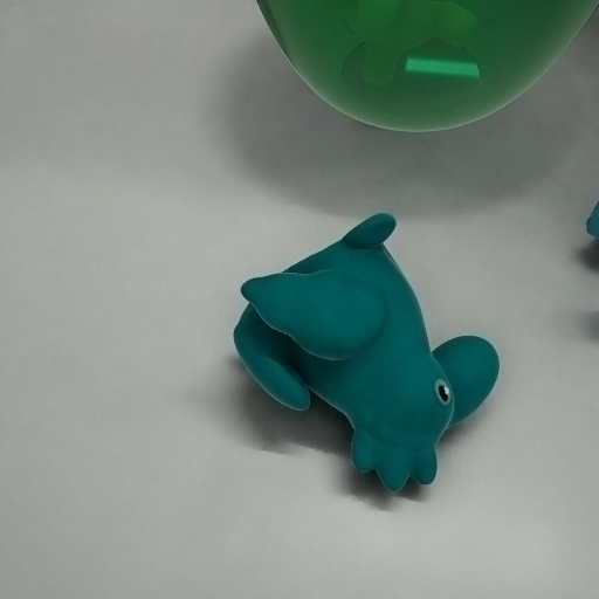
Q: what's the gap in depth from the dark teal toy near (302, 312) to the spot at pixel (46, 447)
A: 37mm behind.
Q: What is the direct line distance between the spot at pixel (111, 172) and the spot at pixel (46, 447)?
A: Best guess: 124mm.
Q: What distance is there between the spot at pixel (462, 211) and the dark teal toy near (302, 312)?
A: Approximately 112mm.
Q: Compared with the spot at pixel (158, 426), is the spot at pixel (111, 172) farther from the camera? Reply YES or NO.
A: YES
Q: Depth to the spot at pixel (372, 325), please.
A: Roughly 174mm.
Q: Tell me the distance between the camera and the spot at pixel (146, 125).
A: About 294mm from the camera.
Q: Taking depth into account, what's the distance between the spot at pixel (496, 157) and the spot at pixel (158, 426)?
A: I'd say 174mm.
